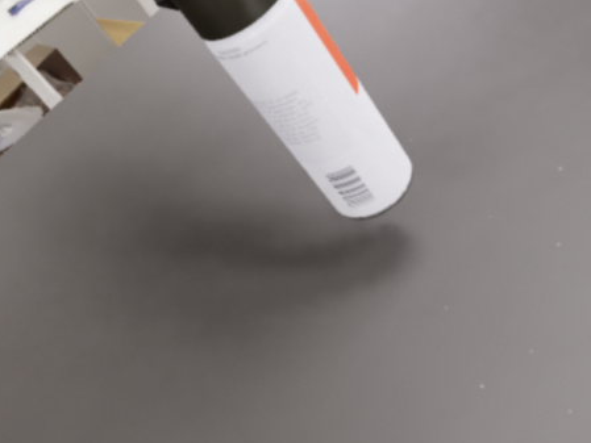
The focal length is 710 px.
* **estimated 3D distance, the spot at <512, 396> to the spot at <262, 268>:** 21.0 centimeters
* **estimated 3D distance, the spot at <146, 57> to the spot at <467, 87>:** 48.6 centimeters
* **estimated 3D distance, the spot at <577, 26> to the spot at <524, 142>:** 11.7 centimeters
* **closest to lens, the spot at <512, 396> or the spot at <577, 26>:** the spot at <512, 396>
